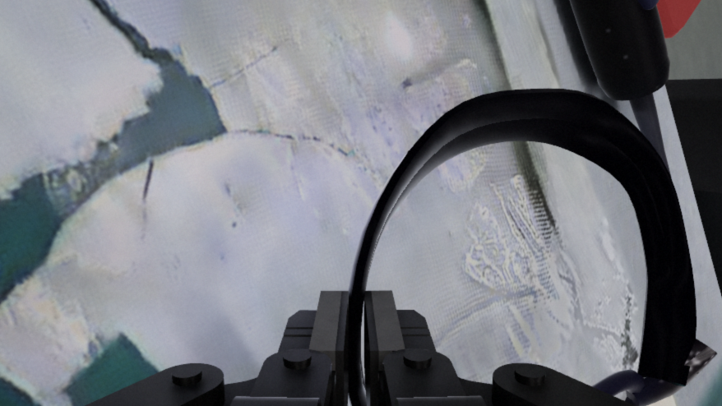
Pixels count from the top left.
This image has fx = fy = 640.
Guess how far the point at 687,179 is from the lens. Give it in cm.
37.1 cm
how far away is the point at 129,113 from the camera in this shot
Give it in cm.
17.3 cm
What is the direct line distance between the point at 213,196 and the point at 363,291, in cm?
6.5 cm
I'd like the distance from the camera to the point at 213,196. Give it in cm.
19.2 cm
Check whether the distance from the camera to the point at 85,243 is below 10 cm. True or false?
false
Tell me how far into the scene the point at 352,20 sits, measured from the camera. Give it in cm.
21.4 cm
